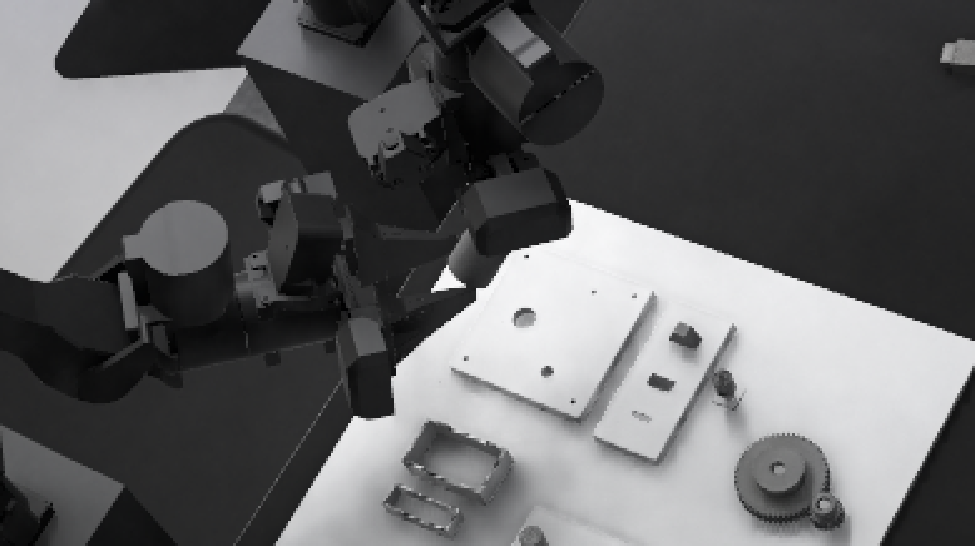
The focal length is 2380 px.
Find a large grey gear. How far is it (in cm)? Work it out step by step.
Location: (783, 449)
Endpoints: (751, 513), (810, 440)
Apparent size = sqrt((810 - 751)^2 + (513 - 440)^2) = 94 px
True size ≈ 6.3 cm
Depth = focal length * true size / apparent size = 2380 * 6.3 / 94 = 159.5 cm
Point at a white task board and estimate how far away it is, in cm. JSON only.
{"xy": [600, 412], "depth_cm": 165.0}
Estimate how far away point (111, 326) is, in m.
1.56
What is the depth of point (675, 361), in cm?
164.1
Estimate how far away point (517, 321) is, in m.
1.70
